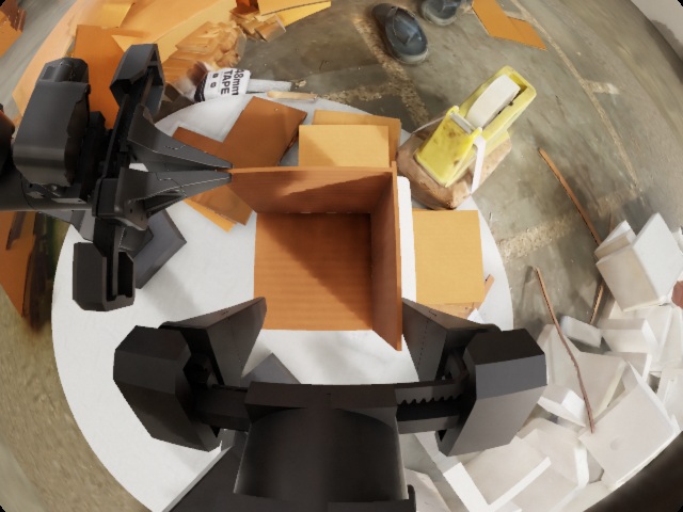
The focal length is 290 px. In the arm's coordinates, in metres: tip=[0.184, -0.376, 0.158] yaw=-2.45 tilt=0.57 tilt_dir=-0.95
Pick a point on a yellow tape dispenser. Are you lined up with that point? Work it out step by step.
Yellow tape dispenser: pixel (456, 160)
Going straight down, the gripper lands at: (330, 302)
Error right in the picture: about 0.178 m
Error up in the picture: about 0.196 m
Picture right, in the arm's axes = (cos(yaw), sin(yaw)) = (cos(-2.45), sin(-2.45)) = (-0.770, -0.638)
Picture up, in the arm's axes = (-sin(yaw), cos(yaw)) = (0.638, -0.770)
Move = error right * picture right + error up * picture up = 0.178 * (-0.770, -0.638) + 0.196 * (0.638, -0.770) = (-0.012, -0.264) m
Goal = tip + move = (0.184, -0.376) + (-0.012, -0.264) = (0.172, -0.640) m
Distance to move = sqrt((-0.012)^2 + (-0.264)^2) = 0.264 m
Lined up (within 0.02 m)? 0.264 >= 0.02, so no
